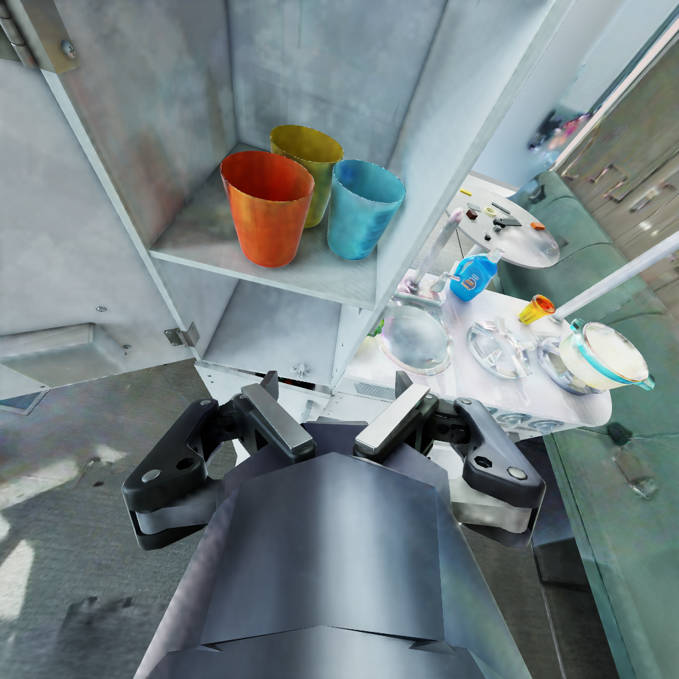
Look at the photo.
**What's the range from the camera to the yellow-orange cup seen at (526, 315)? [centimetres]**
56.1 cm.

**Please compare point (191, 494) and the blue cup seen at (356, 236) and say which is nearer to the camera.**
Point (191, 494).

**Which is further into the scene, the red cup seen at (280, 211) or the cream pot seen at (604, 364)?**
The cream pot.

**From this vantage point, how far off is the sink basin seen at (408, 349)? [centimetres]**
53.8 cm.

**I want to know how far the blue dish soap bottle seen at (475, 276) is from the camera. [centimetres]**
51.5 cm.

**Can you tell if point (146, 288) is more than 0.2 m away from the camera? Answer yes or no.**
Yes.

